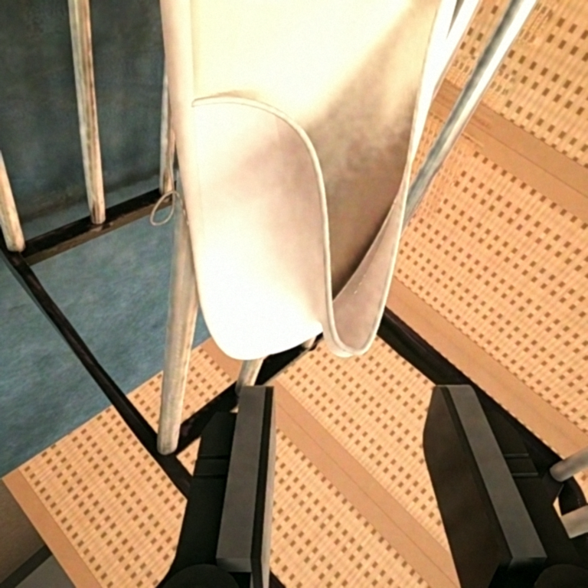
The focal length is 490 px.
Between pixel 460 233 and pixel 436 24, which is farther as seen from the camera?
pixel 460 233

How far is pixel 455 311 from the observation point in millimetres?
984

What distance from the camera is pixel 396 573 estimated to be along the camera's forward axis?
902mm

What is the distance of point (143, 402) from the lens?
104.1 cm

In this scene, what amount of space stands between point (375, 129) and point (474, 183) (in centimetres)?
77.7

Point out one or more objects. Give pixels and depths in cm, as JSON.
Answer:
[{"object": "white slipper", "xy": [319, 185], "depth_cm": 10.3}]

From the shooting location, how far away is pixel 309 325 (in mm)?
188

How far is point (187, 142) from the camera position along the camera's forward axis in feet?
0.319

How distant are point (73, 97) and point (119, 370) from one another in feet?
1.193

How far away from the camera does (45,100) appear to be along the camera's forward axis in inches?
11.52

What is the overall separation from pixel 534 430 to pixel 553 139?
1.775 feet

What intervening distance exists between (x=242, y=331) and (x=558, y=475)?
0.236 meters

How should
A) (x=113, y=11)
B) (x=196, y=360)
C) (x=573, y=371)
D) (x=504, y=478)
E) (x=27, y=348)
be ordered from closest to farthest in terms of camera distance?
(x=504, y=478) < (x=113, y=11) < (x=27, y=348) < (x=573, y=371) < (x=196, y=360)

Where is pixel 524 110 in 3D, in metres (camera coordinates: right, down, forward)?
(0.360, -0.287, 0.761)

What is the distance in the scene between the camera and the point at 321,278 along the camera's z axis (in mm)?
146

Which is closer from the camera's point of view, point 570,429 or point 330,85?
point 330,85

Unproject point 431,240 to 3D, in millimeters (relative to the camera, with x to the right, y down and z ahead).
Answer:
(271, -105, 958)

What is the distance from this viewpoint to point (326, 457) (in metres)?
0.986
